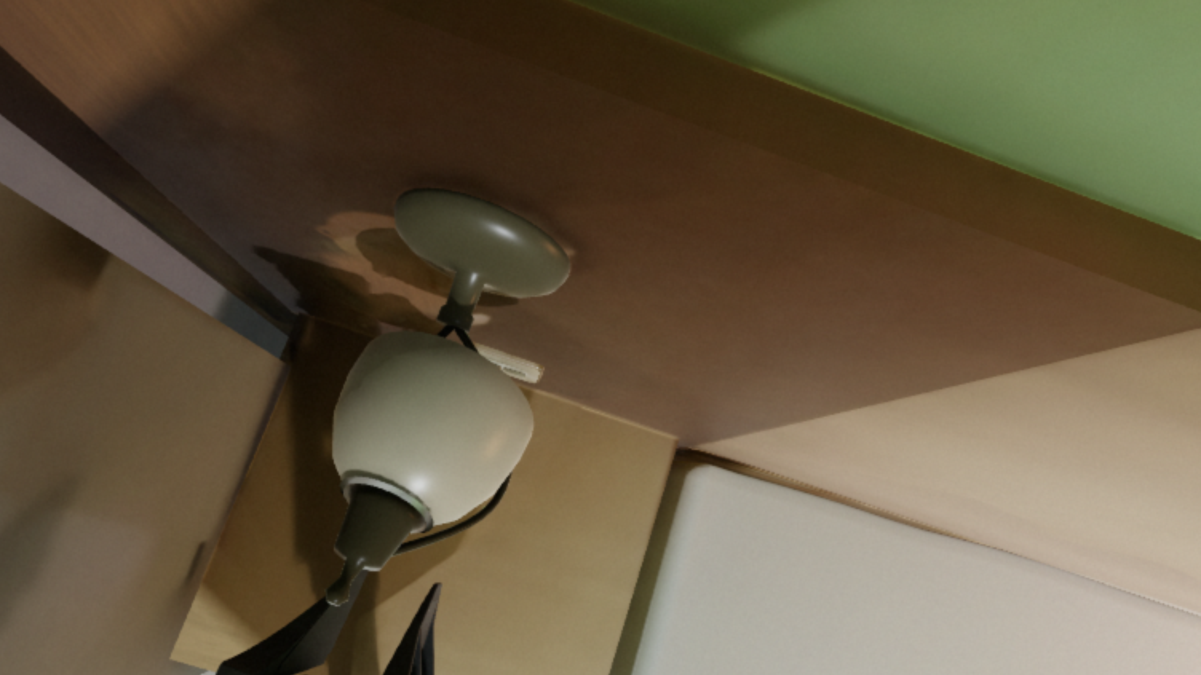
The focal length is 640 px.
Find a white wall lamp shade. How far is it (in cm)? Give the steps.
Pixel: (424, 452)
Edges: (334, 462), (512, 470)
Size in the image = √((512 - 334)² + (470 - 462)²) = 178 px
Real size ≈ 9.5 cm
Depth = focal length × real size / size in the image = 640 × 9.5 / 178 = 34.2 cm
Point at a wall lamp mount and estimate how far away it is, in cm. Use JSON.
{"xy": [521, 252], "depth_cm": 34.3}
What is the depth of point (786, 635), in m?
0.803
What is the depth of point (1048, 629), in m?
0.851
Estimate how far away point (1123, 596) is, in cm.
88.0
